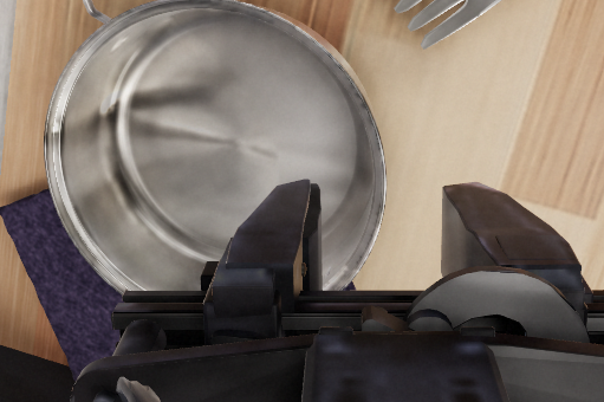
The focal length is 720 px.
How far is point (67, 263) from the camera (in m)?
0.26
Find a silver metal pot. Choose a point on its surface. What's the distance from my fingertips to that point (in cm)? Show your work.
Where the fingertips would meet: pixel (381, 217), depth ~ 17.7 cm
Silver metal pot: pixel (127, 169), depth ~ 24.5 cm
Forward = object depth - fingertip depth = 24.5 - 17.7 = 6.8 cm
Right of the fingertips ~ -8.4 cm
Down from the fingertips ~ -0.5 cm
Total distance = sqrt(forward**2 + right**2 + down**2) = sqrt(6.8**2 + (-8.4)**2 + (-0.5)**2) = 10.8 cm
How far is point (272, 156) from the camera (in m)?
0.24
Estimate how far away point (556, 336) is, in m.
0.12
